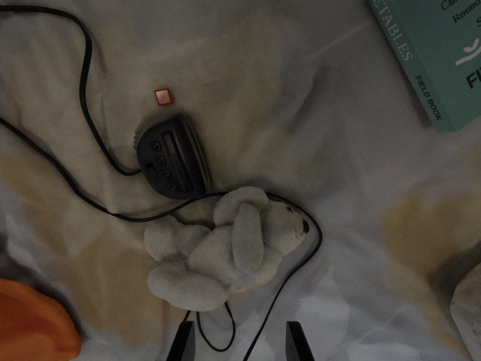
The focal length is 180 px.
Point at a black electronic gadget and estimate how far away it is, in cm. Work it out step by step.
Position in the image: (151, 152)
Endpoints: (157, 119), (183, 199)
Span in the image = √((183 - 157)² + (199 - 119)²) = 84 px
True span ≈ 9.1 cm
Depth = focal length · true span / span in the image = 180 · 9.1 / 84 = 19.5 cm
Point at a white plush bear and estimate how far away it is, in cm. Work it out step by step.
Position in the image: (218, 256)
Endpoints: (147, 278), (304, 219)
Span in the image = √((304 - 147)² + (278 - 219)²) = 168 px
True span ≈ 17.6 cm
Depth = focal length · true span / span in the image = 180 · 17.6 / 168 = 18.9 cm
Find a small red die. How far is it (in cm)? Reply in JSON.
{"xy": [161, 98], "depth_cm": 19.3}
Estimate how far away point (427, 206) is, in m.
0.272
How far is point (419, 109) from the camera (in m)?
0.219
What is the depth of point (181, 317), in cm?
27.7
